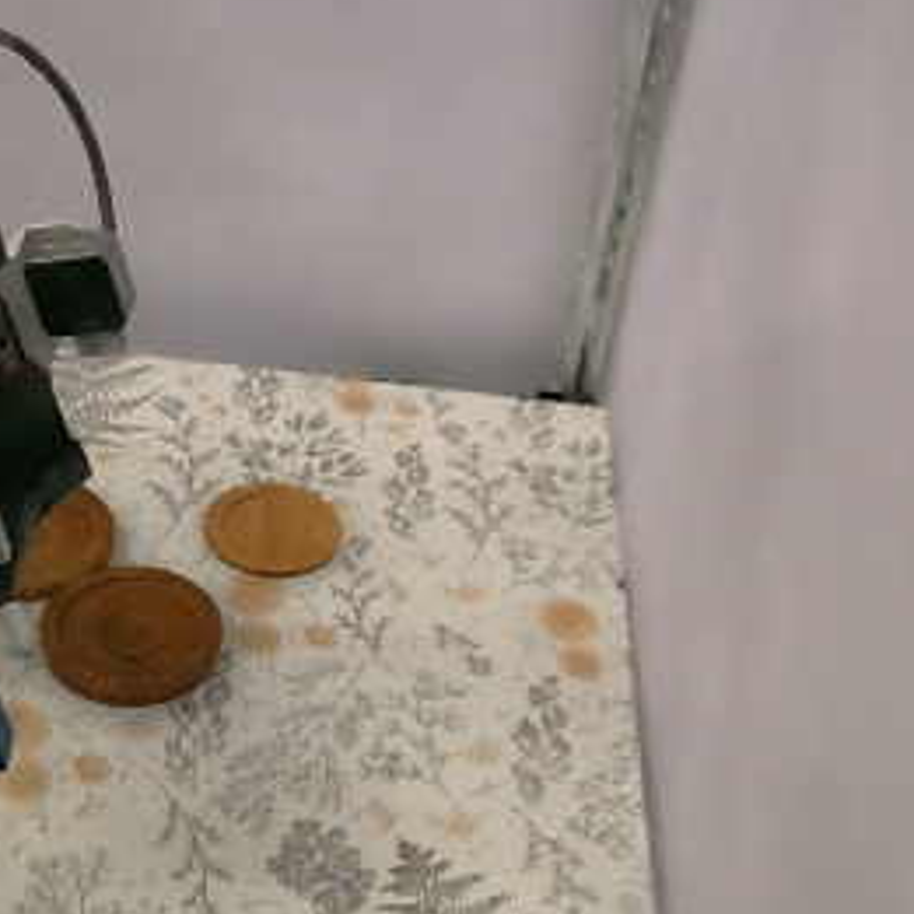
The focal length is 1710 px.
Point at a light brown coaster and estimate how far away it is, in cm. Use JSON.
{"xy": [278, 537], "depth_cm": 112.0}
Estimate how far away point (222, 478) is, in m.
1.17
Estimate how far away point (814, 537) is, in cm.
74.3
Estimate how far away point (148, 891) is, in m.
0.91
